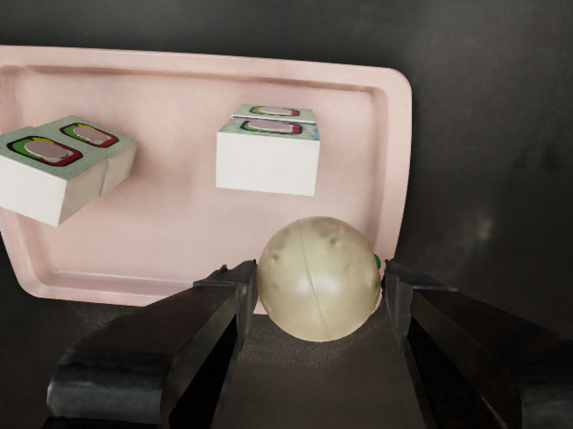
Centering the tool tip on the small block near (262, 145) calls for a sideways translation of 2 cm left.
The fingertips would draw level with the small block near (262, 145) after a forward move of 2 cm.
